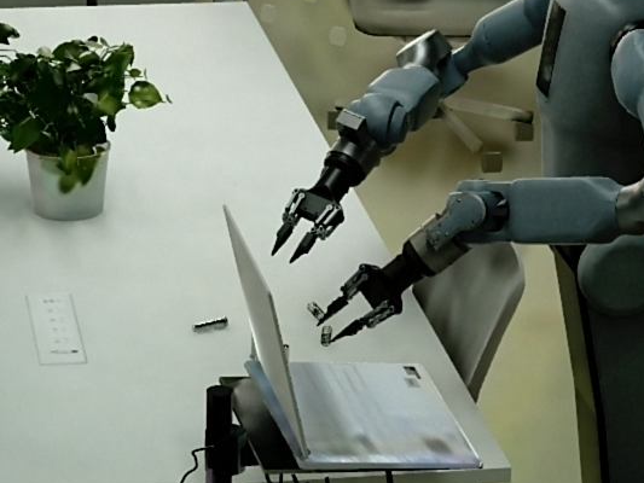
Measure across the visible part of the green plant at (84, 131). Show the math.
True size ≈ 31.7 cm
Edges: (72, 40), (97, 216)
Size in pixels = √((97 - 72)² + (216 - 40)²) = 178 px
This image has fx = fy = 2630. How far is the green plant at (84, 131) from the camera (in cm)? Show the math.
Distance from the camera = focal length · true size / size in pixels = 2630 · 31.7 / 178 = 468.4 cm
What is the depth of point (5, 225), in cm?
463.7
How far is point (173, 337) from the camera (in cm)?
418.6
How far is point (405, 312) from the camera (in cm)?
431.7
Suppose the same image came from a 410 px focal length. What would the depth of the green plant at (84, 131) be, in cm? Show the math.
Distance from the camera = focal length · true size / size in pixels = 410 · 31.7 / 178 = 73.0 cm
